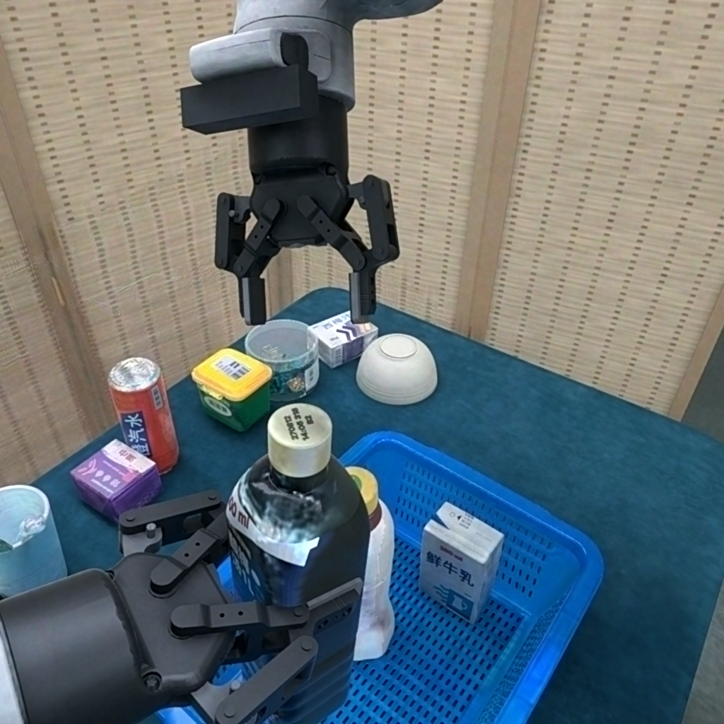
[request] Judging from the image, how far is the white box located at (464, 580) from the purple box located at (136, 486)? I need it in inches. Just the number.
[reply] 14.6
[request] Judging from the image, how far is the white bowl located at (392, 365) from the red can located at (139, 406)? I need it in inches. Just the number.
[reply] 13.2
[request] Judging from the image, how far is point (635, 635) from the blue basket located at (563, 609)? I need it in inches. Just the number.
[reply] 5.9
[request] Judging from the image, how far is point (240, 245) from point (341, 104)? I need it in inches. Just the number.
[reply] 5.4
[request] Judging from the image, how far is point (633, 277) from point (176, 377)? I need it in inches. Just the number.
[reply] 40.9
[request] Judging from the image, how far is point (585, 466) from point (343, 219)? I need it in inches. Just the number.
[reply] 19.6
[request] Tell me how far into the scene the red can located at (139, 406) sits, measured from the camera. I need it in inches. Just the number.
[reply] 27.4
